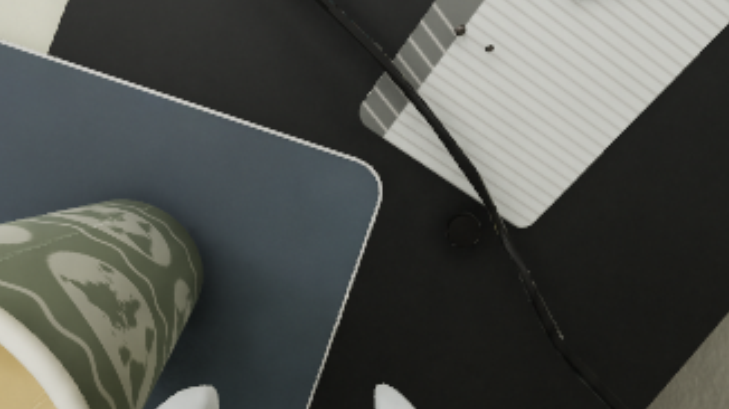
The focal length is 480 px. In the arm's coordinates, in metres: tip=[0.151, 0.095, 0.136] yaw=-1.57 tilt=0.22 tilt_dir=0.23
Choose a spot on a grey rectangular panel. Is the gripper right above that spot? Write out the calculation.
Grey rectangular panel: at (625, 45)
Going straight down, the gripper lands at: (323, 226)
Error right in the image ≈ 0.105 m
Error up in the image ≈ 0.063 m
Image right, in the arm's axes = (cos(yaw), sin(yaw)) = (cos(-1.57), sin(-1.57)) = (0.001, -1.000)
Image up, in the arm's axes = (-sin(yaw), cos(yaw)) = (1.000, 0.001)
Move = error right × image right + error up × image up = 0.105 × (0.001, -1.000) + 0.063 × (1.000, 0.001) = (0.063, -0.105) m
Target = tip + move = (0.151, 0.095) + (0.063, -0.105) = (0.214, -0.010) m
Length of the move = √(0.063² + (-0.105)²) = 0.122 m
Lined up (within 0.02 m)? 0.122 ≥ 0.02, so no
